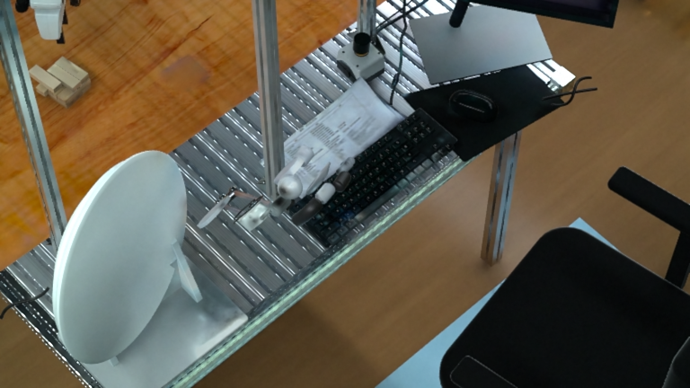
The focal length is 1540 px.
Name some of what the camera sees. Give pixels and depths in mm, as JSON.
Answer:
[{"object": "mouse", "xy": [485, 107], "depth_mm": 3181}, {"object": "grey button box", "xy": [355, 64], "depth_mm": 3220}, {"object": "long block", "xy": [52, 83], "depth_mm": 3208}, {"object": "black keyboard", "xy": [401, 165], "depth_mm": 3116}]

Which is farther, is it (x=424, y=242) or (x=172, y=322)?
(x=424, y=242)

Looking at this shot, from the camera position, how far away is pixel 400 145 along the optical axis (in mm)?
3143

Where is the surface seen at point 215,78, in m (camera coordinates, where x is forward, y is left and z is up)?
(3.270, 0.275, 0.245)

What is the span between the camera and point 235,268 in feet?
9.88

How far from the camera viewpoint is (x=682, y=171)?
4034mm

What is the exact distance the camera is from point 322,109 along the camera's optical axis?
322.6cm

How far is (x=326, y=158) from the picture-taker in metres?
3.15

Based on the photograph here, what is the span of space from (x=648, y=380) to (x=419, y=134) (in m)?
0.69

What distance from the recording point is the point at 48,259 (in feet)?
9.92

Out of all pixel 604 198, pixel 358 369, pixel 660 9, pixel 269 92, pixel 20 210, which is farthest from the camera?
pixel 660 9

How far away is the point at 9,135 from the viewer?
125.58 inches

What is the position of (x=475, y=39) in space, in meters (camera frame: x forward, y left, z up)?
(3.319, -0.281, 0.333)

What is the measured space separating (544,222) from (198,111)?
44.01 inches

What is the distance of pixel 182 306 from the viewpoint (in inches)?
116.01

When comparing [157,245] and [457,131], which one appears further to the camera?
[457,131]

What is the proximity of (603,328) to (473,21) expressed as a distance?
28.20 inches

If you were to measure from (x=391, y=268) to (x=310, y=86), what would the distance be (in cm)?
76.3
